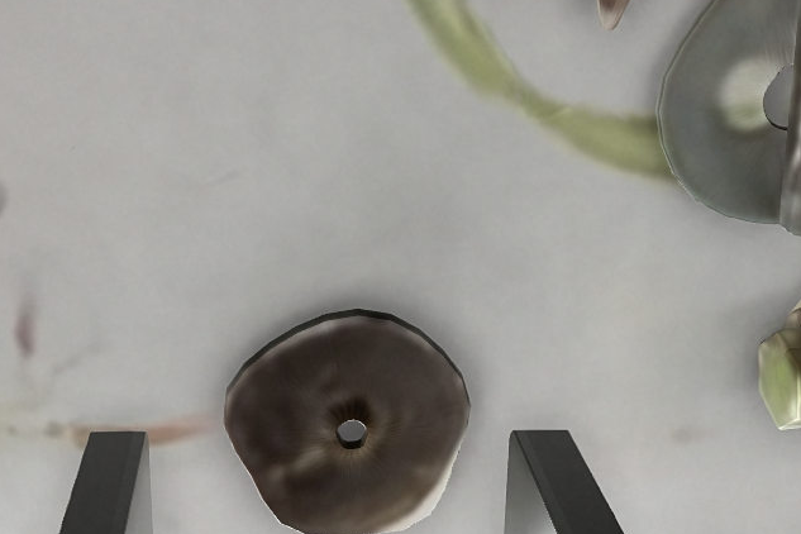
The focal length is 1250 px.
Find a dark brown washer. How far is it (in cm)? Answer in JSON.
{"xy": [406, 384], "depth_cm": 16.7}
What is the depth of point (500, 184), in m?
0.16
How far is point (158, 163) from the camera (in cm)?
16.1
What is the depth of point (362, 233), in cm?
16.4
